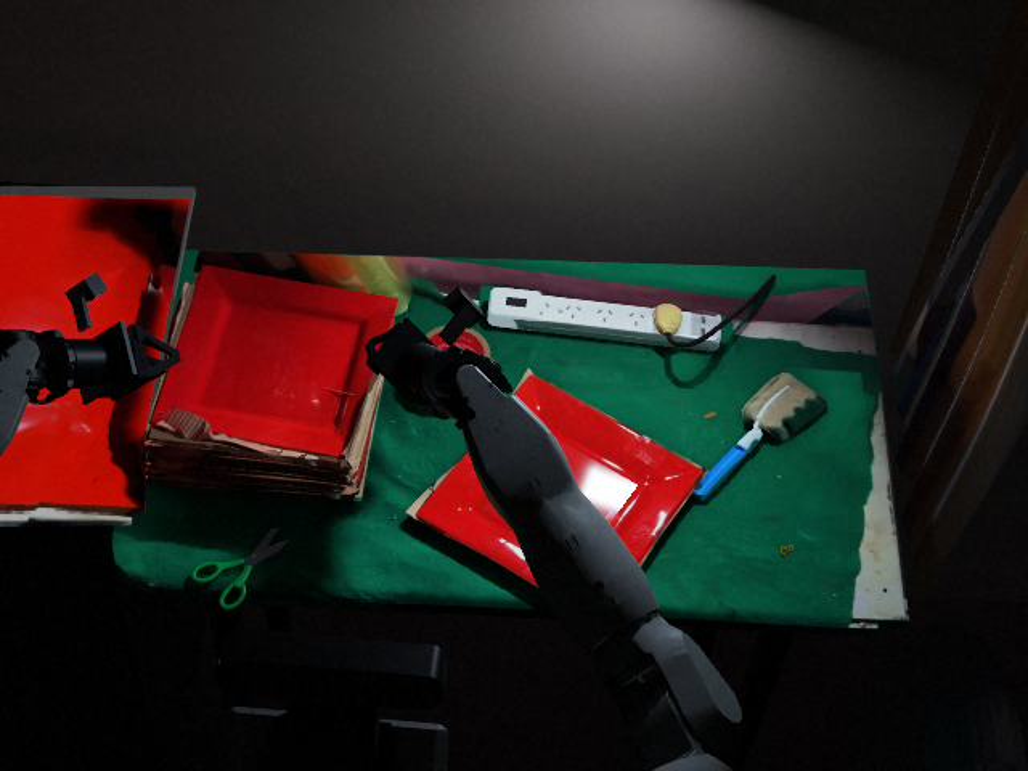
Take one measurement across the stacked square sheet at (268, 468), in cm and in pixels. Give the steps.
Physical span ~ 23.8 cm
Endpoints: (148, 455), (348, 478)
Span in pixels = sqrt((348 - 148)**2 + (478 - 455)**2) = 201 px
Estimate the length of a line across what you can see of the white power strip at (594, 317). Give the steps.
Physical span ~ 21.6 cm
Endpoints: (488, 305), (655, 325)
Span in pixels = sqrt((655 - 488)**2 + (325 - 305)**2) = 168 px
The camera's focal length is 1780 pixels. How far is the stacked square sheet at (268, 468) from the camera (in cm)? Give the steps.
Distance from the camera = focal length * physical span / span in pixels = 1780 * 23.8 / 201 = 210.8 cm
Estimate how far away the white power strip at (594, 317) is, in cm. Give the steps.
Distance from the camera = focal length * physical span / span in pixels = 1780 * 21.6 / 168 = 228.9 cm
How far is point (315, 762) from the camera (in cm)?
138.0
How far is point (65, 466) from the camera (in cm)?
209.7
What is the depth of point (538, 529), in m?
1.89
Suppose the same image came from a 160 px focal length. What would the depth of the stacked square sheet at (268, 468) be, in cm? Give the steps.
Distance from the camera = focal length * physical span / span in pixels = 160 * 23.8 / 201 = 18.9 cm
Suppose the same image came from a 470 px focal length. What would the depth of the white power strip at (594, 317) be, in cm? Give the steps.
Distance from the camera = focal length * physical span / span in pixels = 470 * 21.6 / 168 = 60.4 cm
